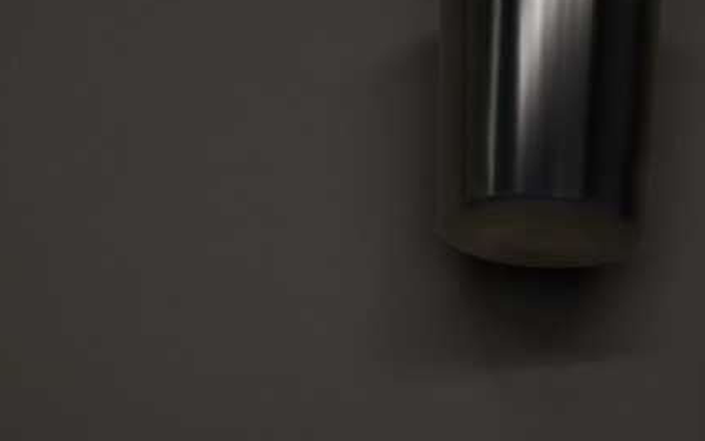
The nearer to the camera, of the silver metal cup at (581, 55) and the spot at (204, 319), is the silver metal cup at (581, 55).
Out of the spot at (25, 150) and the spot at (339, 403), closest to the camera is the spot at (339, 403).
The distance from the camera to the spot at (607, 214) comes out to 18.7 cm.
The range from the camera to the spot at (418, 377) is 22.0 cm.
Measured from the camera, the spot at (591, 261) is 21.4 cm away.
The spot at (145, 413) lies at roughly 22.4 cm from the camera.
